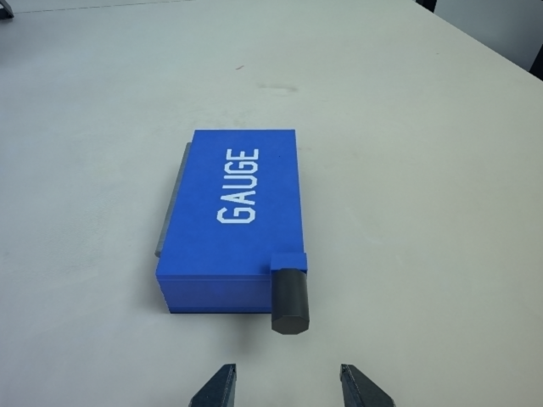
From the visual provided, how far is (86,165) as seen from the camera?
0.249m

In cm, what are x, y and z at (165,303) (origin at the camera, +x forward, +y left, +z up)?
(17.3, 5.0, -4.7)

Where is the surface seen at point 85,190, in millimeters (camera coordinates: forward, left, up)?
(231, 116, 8)

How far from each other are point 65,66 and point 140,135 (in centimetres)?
15.8

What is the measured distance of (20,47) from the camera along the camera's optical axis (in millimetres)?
395

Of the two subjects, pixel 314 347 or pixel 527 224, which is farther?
pixel 527 224

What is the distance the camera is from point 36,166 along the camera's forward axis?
249 millimetres

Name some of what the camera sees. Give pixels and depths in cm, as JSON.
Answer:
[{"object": "case", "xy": [232, 226], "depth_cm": 16.5}]

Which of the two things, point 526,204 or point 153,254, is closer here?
point 153,254

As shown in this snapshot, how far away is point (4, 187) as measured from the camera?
233 mm

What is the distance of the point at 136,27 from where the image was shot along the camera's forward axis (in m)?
0.435

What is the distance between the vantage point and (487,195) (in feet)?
0.736

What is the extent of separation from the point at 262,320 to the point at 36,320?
0.102 metres

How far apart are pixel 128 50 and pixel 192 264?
0.322 meters

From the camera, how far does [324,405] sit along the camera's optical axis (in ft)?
0.464

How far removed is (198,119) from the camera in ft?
0.950

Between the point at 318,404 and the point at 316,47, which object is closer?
the point at 318,404

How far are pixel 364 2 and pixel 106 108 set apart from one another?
37.3 cm
